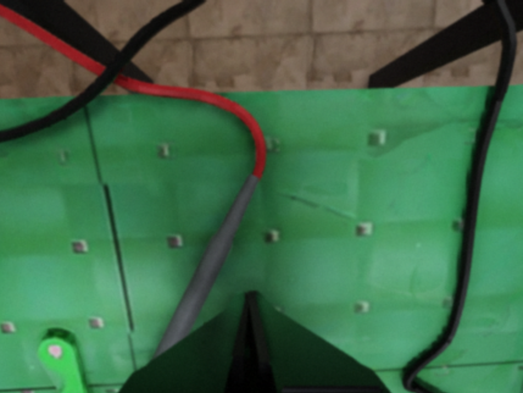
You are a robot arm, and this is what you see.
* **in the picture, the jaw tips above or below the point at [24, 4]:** below
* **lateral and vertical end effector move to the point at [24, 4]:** 0.238 m left and 0.271 m up
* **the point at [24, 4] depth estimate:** 0.316 m
